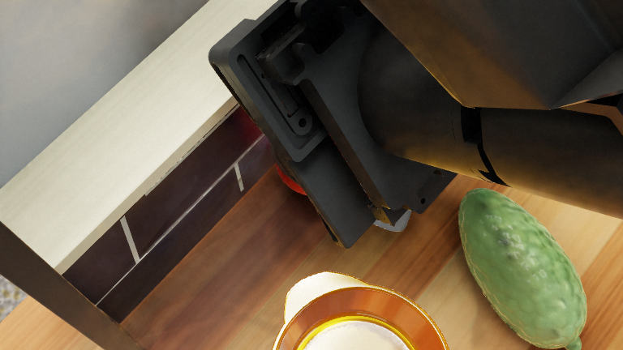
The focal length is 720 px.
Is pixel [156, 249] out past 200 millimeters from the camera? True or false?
True.

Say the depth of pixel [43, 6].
233 millimeters.

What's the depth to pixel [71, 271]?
286 millimeters.

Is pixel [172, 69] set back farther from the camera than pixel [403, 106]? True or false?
True.

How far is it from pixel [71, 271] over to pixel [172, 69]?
92 millimeters.

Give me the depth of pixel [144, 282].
361 millimeters.

